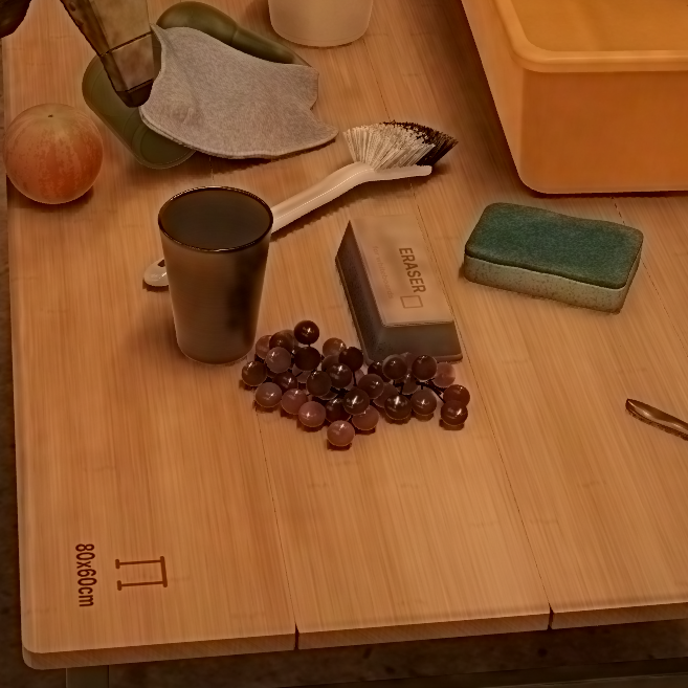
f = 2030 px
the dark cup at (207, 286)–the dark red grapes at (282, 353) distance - 0.06 metres
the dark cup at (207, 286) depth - 1.27 metres
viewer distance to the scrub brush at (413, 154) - 1.48 metres
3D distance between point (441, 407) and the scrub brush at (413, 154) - 0.26 metres
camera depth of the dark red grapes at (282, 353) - 1.29 metres
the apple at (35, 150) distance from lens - 1.43 metres
